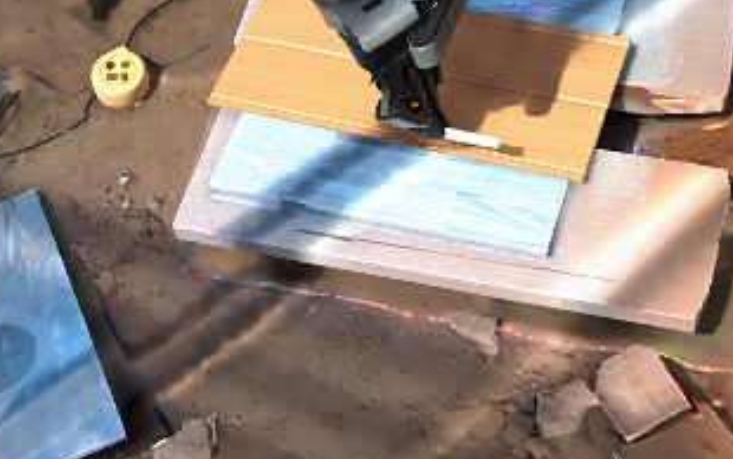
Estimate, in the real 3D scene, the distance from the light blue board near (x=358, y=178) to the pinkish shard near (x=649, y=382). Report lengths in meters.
0.39 metres
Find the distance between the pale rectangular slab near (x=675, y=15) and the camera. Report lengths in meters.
1.73 metres
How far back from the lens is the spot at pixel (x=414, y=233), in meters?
1.59 metres
